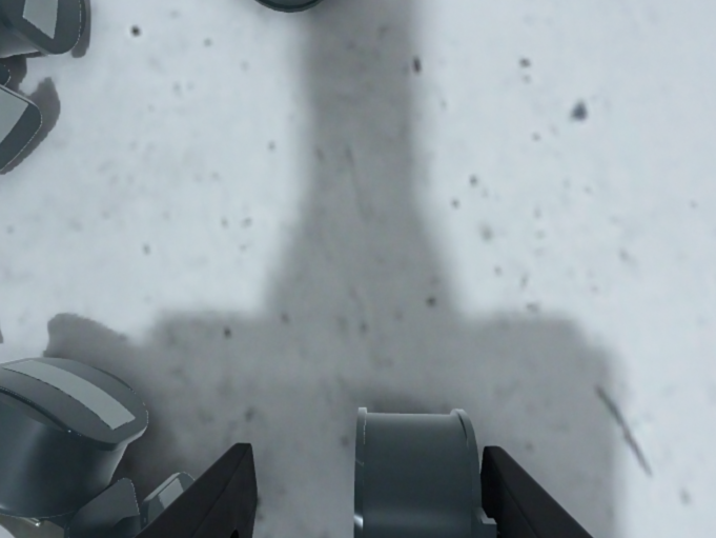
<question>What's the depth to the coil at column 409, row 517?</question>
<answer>roughly 0.09 m</answer>
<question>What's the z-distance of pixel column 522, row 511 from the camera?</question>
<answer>roughly 0.08 m</answer>
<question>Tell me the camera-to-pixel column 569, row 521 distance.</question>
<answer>roughly 0.07 m</answer>
